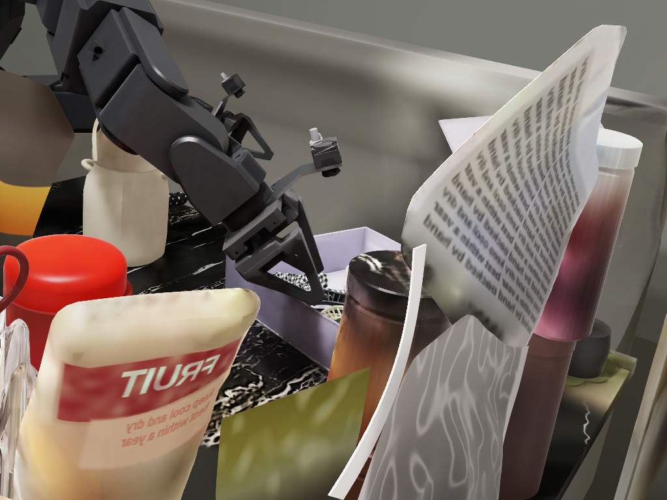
ok so the surface at (75, 95) and the flat packaging pouch seen at (474, 264), which one is further away from the camera in this shot
Reply in plain English. -> Depth comparison of the surface at (75, 95) and the flat packaging pouch seen at (474, 264): the farther is the surface at (75, 95).
How much greater is the camera distance to the surface at (108, 157) than to the cream pouch seen at (131, 374)? No need to be exact. Reply in plain English. -> Relative to the cream pouch seen at (131, 374), the surface at (108, 157) is further back by 62 centimetres.
Could you estimate how far the surface at (518, 271) is from the camera? No need to be exact. Reply in plain English. -> Along the camera's viewing axis, the surface at (518, 271) is 54 centimetres out.
Find the distance between the surface at (397, 301) and the camera. No need to be exact. Reply in plain English. -> The camera depth at the surface at (397, 301) is 55 centimetres.
Is the surface at (593, 308) farther from the camera than the surface at (40, 163)? True or false? -> false
